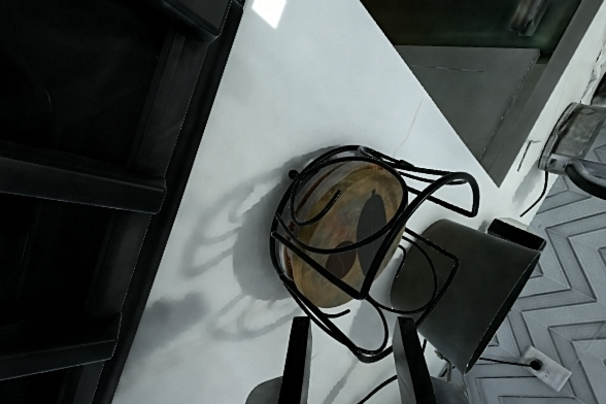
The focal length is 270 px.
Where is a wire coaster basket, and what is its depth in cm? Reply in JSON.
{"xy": [394, 223], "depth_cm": 10.9}
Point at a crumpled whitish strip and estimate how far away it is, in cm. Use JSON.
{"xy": [604, 52], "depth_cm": 56.4}
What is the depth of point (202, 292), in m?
0.154
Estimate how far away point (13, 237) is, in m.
0.108
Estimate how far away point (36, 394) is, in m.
0.122
